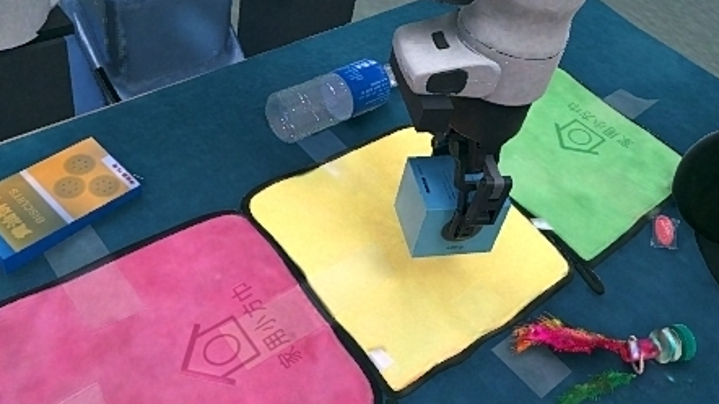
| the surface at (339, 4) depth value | 125 cm |
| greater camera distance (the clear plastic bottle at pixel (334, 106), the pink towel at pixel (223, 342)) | the clear plastic bottle |
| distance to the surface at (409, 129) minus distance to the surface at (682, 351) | 18 cm |
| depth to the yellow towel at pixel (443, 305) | 77 cm |
